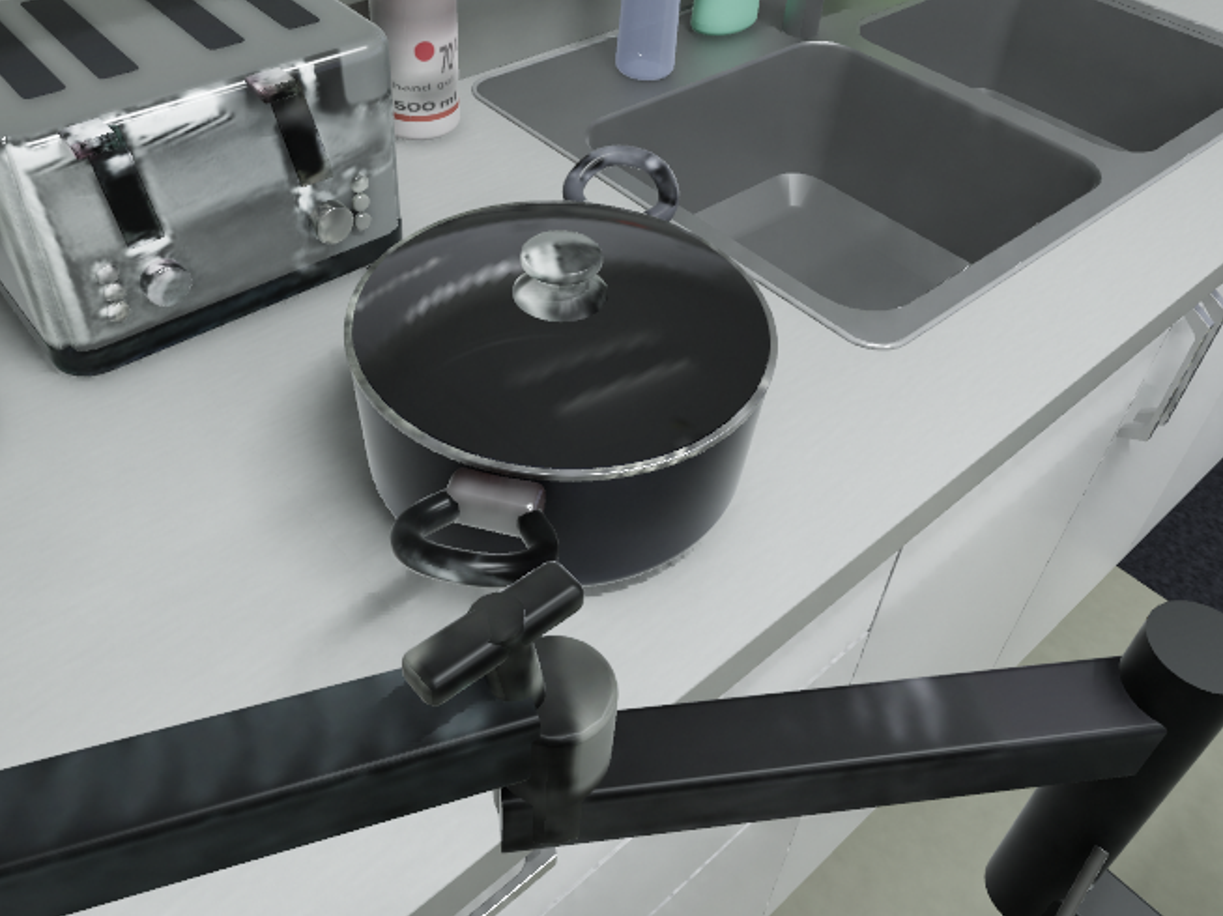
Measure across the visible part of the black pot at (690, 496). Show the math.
True span ≈ 20.3 cm
Edge pixels: (374, 478), (732, 498)
Span in the image = sqrt((732 - 374)^2 + (498 - 478)^2) = 359 px
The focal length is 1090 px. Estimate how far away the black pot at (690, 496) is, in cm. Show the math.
Depth = focal length * true span / span in the image = 1090 * 20.3 / 359 = 61.6 cm
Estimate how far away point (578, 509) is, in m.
0.55
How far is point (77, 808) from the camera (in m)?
0.21
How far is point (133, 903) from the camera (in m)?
0.48
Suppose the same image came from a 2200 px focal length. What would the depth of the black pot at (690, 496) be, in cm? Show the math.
Depth = focal length * true span / span in the image = 2200 * 20.3 / 359 = 124.4 cm
